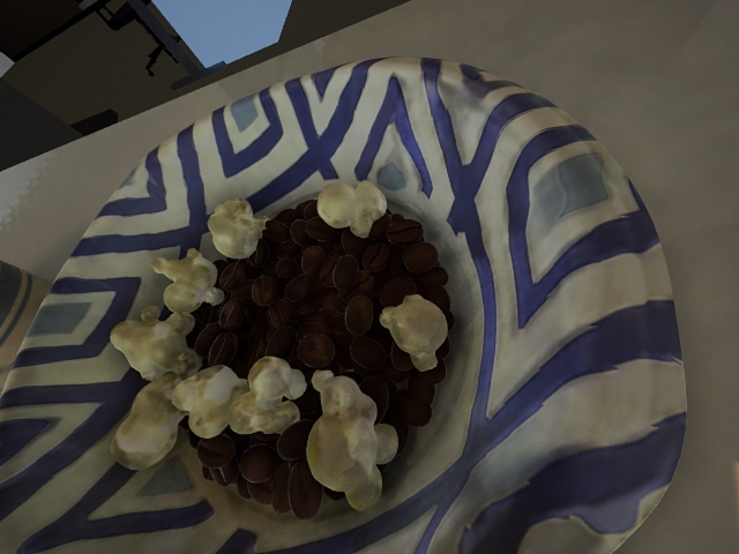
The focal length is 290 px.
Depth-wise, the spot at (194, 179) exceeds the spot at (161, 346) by 2.1 centimetres.
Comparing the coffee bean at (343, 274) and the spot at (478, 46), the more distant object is the spot at (478, 46).
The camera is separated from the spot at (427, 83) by 6.6 centimetres.
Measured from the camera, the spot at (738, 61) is 8.0 centimetres away.
